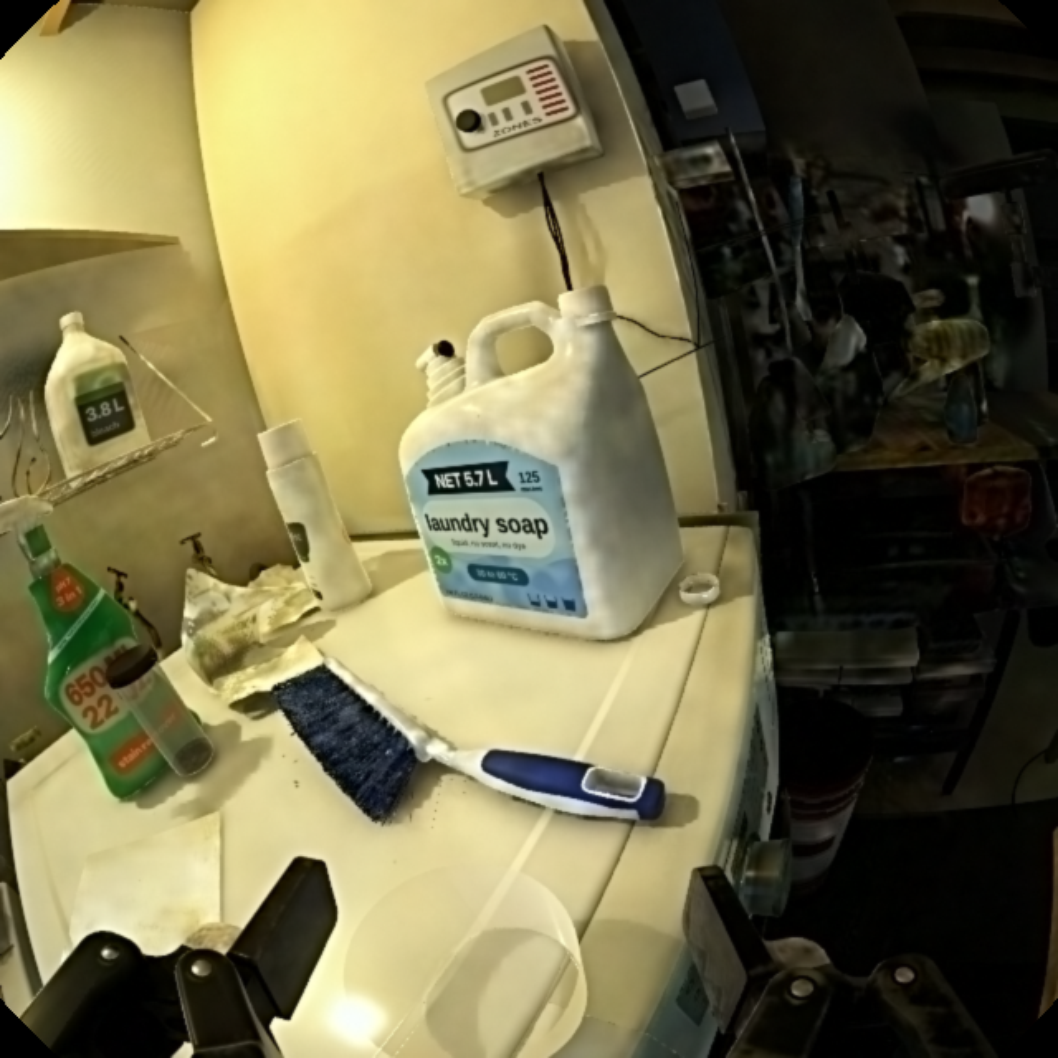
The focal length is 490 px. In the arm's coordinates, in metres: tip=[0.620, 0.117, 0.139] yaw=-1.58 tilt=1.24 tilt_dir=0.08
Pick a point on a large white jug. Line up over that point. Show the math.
Large white jug: pixel (552, 473)
Going straight down, the gripper lands at: (579, 976)
Error right in the picture ≈ 0.030 m (measured in the arm's xy plane; from this camera angle, the point appears left of the landing spot)
Error up in the picture ≈ 0.251 m
Picture right, in the arm's axes = (cos(yaw), sin(yaw)) = (cos(-1.58), sin(-1.58)) = (-0.009, -1.000)
Picture up, in the arm's axes = (-sin(yaw), cos(yaw)) = (1.000, -0.009)
Move = error right × picture right + error up × picture up = 0.030 × (-0.009, -1.000) + 0.251 × (1.000, -0.009) = (0.251, -0.032) m
Target = tip + move = (0.620, 0.117) + (0.251, -0.032) = (0.871, 0.085) m
Length of the move = √(0.251² + (-0.032)²) = 0.253 m
Lined up before the move (within 0.02 m)? 0.253 ≥ 0.02, so no
